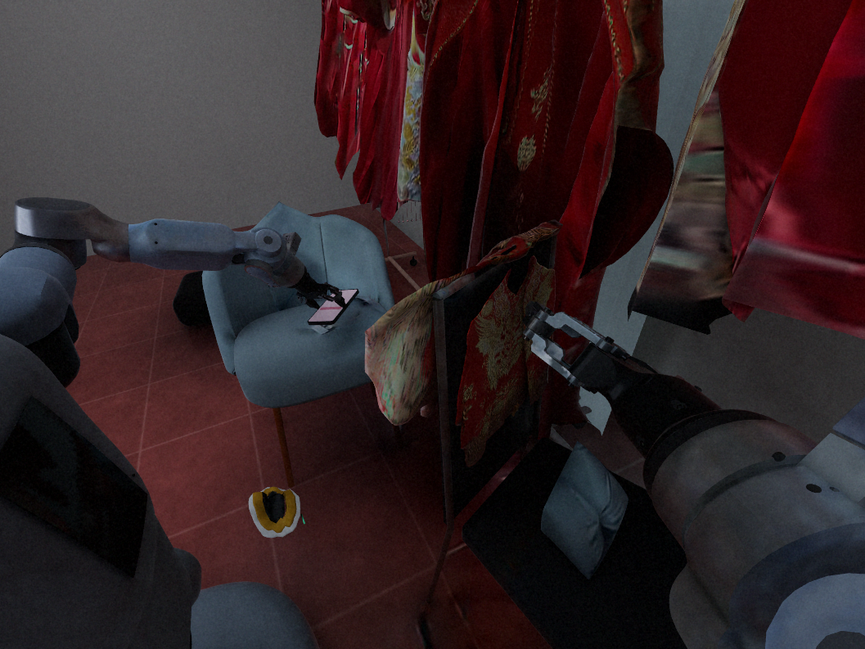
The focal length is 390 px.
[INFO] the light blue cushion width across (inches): 5.0
